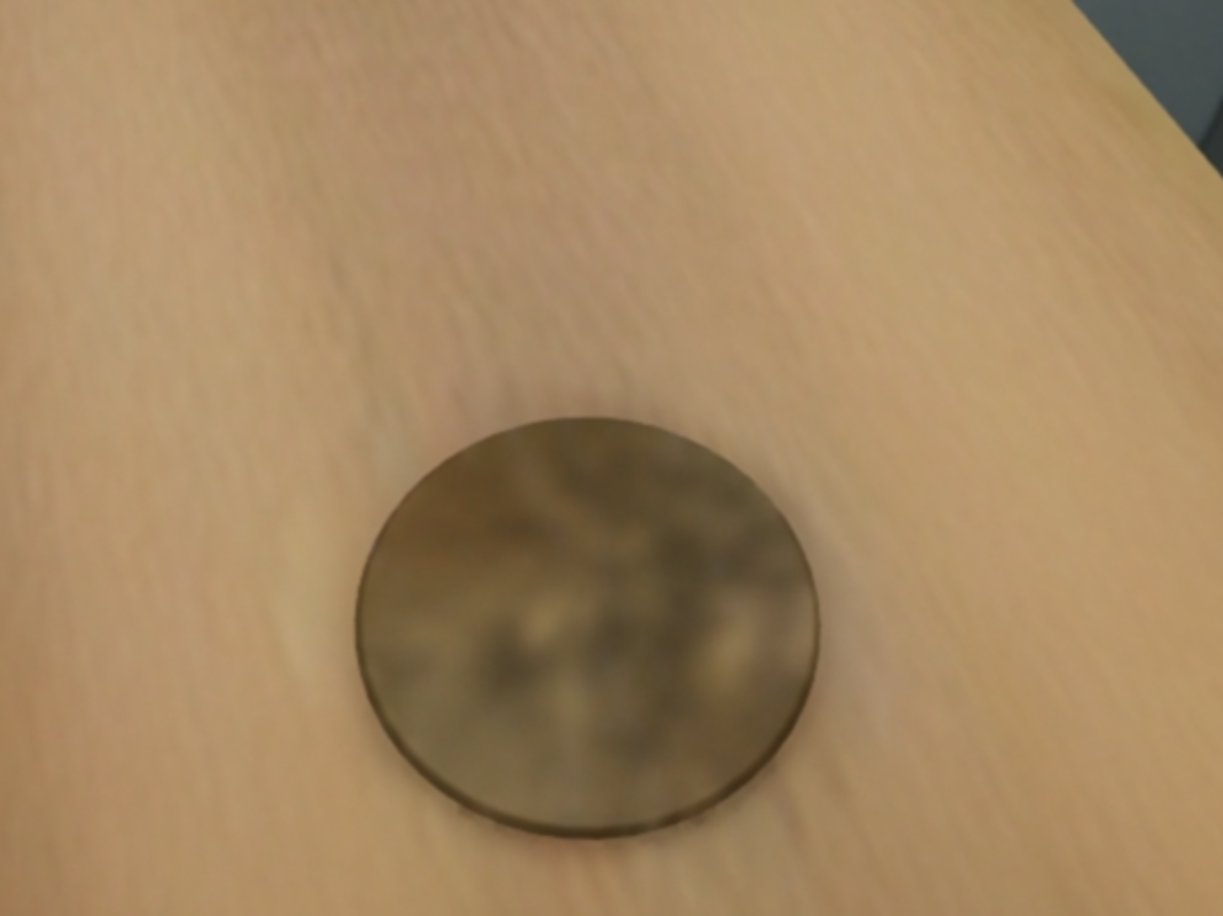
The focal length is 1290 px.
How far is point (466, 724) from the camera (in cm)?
13.4
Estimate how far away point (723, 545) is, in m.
0.144
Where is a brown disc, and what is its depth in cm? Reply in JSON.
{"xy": [652, 586], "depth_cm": 14.1}
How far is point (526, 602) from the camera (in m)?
0.141
